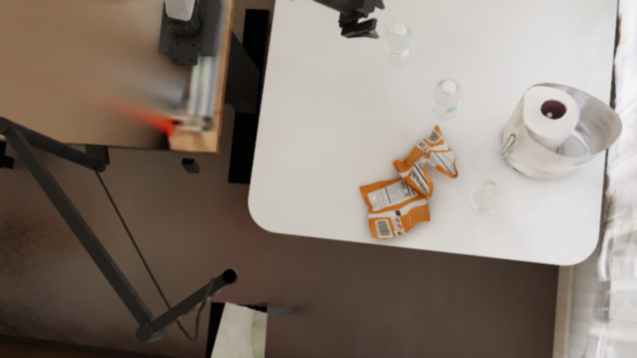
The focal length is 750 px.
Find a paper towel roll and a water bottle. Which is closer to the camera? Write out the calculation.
Paper towel roll: pixel (545, 133), depth ≈ 140.9 cm
Water bottle: pixel (399, 51), depth ≈ 162.2 cm
Compare the depths: 140.9 < 162.2
Answer: paper towel roll
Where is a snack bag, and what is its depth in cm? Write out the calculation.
Position in the image: (389, 211)
Edges: (368, 214), (427, 198)
Span in the image = √((427 - 368)² + (214 - 198)²) = 61 px
Actual span ≈ 13.7 cm
Distance = focal length × actual span / span in the image = 750 × 13.7 / 61 = 168.4 cm
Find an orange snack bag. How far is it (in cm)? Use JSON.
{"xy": [430, 147], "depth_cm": 166.5}
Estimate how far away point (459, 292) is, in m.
2.432
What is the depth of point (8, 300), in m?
2.612
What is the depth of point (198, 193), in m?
2.588
